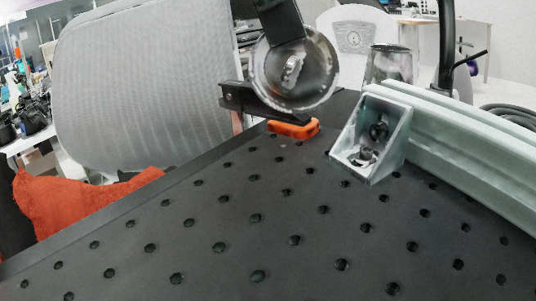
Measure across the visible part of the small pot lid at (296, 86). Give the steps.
True span ≈ 4.1 cm
Edge pixels: (288, 44), (302, 113)
Span in pixels = √((302 - 288)² + (113 - 44)²) = 70 px
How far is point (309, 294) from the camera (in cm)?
8.6
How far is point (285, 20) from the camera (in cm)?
13.2
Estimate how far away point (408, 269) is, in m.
0.083
